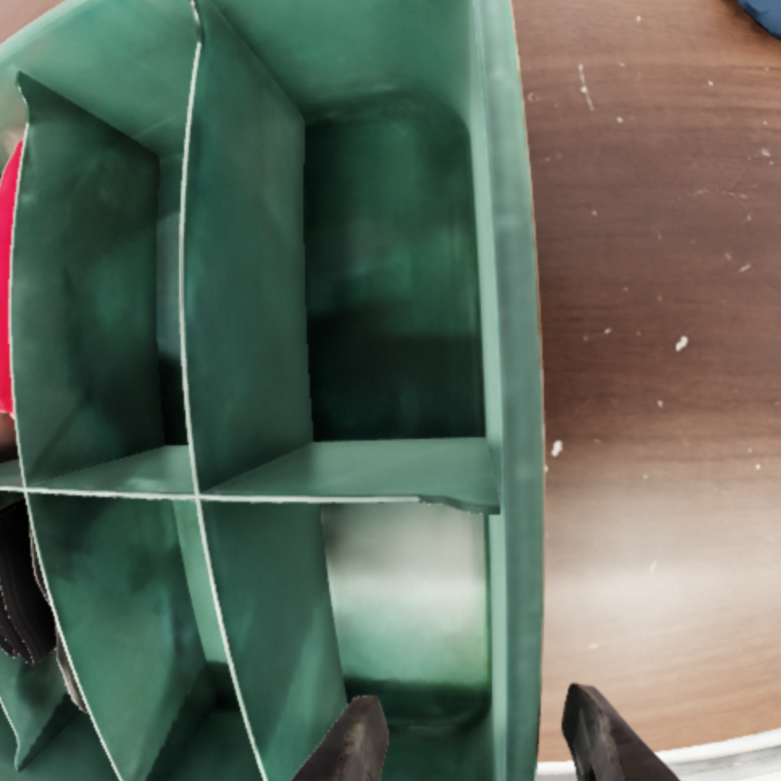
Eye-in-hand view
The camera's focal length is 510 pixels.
I need to center on the point at x=71, y=252. Shift left or right?
1) right 2) left

2) left

How far is the point at x=459, y=522 from my fingertips?
1) 27.0 centimeters 2) 7.1 centimeters 3) 17.3 centimeters 4) 11.0 centimeters

2) 7.1 centimeters

How far do I shift left or right to line up with the point at x=605, y=528?
1) 4.3 centimeters to the left 2) 4.3 centimeters to the right

2) 4.3 centimeters to the right

How far should I advance the hand so its fingertips are level with the point at x=71, y=252?
1) 6.1 centimeters 2) 11.2 centimeters

1) 6.1 centimeters

How far is the point at x=605, y=528 beyond where the jaws currently end, along the gripper axis?
1) 1.6 centimeters 2) 6.8 centimeters 3) 3.3 centimeters

2) 6.8 centimeters

